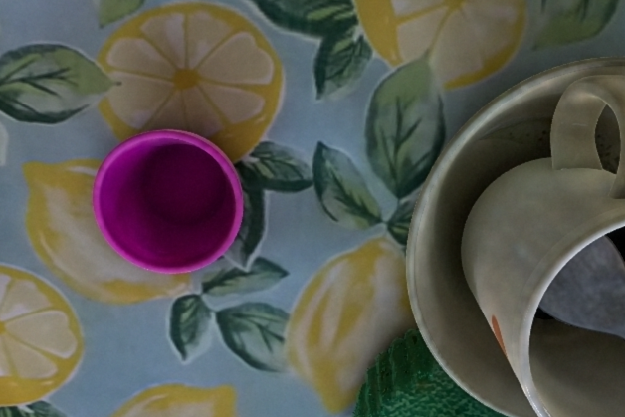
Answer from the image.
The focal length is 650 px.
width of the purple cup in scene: 5.9 centimetres
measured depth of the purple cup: 28.9 centimetres
